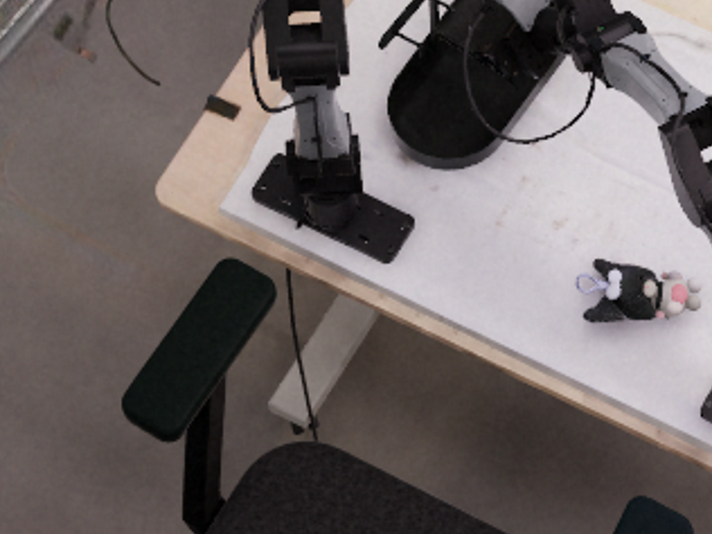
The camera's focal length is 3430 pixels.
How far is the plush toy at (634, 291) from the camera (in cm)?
410.4
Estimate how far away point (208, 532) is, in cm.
422.0
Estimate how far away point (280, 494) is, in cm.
422.7
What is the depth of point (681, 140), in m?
3.76
